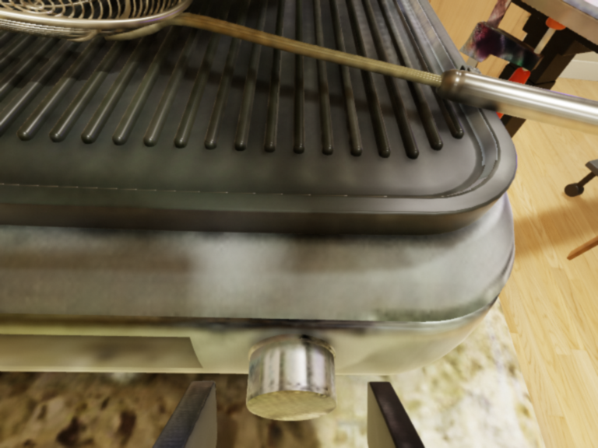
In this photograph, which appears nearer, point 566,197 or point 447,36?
point 447,36

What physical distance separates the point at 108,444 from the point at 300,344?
0.097 m

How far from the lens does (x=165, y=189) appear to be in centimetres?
9.7

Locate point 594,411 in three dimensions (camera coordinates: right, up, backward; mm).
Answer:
(936, -593, -952)

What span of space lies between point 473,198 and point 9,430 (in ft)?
0.656

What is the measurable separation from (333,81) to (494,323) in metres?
0.151

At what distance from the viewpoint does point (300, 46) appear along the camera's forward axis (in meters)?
0.126

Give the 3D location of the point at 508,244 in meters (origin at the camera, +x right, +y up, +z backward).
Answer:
(0.076, -0.007, -0.108)

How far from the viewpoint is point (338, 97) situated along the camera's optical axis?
0.132 metres

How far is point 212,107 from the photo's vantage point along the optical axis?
0.123 m

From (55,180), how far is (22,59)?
7.7 centimetres

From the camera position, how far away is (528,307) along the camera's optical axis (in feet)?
3.731

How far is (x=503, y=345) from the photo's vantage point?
15.6 cm

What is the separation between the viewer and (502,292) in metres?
1.166

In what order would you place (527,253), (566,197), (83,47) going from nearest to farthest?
(83,47), (527,253), (566,197)

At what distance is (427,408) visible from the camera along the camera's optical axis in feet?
0.451

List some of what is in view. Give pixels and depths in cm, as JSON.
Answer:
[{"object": "metal wire skimmer spoon", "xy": [581, 117], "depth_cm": 11.5}]

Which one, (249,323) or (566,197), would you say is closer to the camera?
(249,323)
